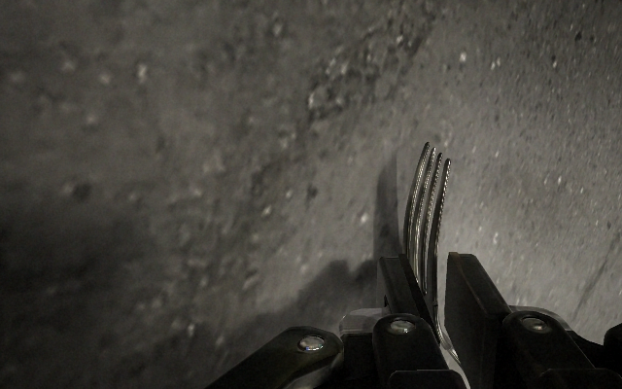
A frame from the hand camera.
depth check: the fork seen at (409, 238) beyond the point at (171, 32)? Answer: Yes.
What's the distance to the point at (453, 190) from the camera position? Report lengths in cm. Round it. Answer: 22
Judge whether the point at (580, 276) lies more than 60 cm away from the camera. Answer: No.
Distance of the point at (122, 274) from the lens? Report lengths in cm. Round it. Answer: 14
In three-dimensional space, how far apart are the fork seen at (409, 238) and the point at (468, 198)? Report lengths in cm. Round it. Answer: 4
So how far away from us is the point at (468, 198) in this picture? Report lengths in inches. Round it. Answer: 9
